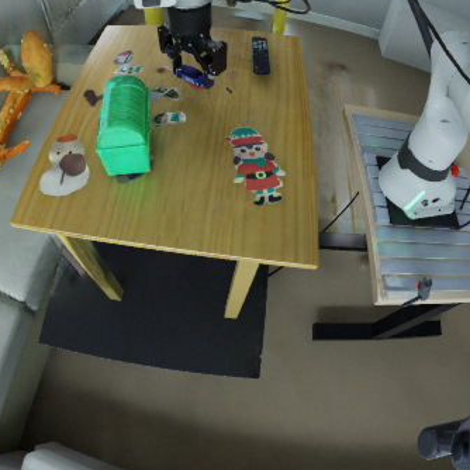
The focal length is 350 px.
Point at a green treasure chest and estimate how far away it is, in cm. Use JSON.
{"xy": [124, 127], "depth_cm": 48.0}
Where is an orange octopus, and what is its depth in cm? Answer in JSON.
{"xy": [37, 51], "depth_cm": 132.9}
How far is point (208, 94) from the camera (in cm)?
66.2
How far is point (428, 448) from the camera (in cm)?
13.7
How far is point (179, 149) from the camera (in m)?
0.593
